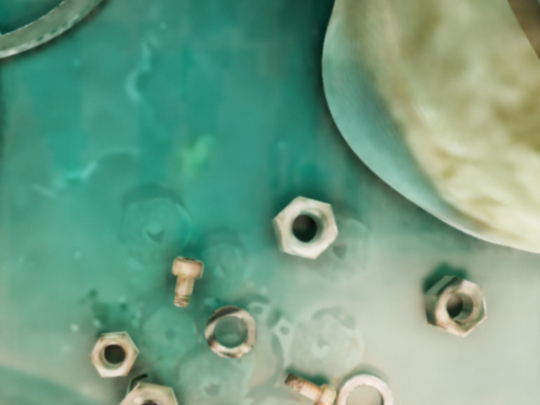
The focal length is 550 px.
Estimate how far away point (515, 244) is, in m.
0.101
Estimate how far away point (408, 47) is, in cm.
7.4
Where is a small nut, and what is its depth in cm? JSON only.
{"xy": [132, 355], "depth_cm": 11.5}
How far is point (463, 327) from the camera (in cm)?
11.9
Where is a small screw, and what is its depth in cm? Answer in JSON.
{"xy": [182, 295], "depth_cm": 11.6}
